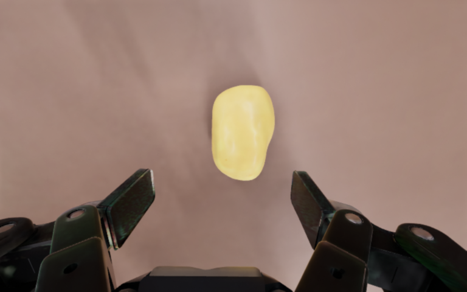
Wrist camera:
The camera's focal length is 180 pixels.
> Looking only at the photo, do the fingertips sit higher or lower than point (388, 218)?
higher
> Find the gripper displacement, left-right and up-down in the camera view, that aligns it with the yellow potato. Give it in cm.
1.4 cm to the right, then 2.8 cm up
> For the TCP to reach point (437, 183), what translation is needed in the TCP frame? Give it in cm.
25.6 cm to the right, then 5.6 cm down, then 8.3 cm forward
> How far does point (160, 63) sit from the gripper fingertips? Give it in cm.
13.3 cm
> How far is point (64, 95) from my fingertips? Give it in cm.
20.0 cm
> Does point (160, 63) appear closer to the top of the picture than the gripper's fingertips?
yes
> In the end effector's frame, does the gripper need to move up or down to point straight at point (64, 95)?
up
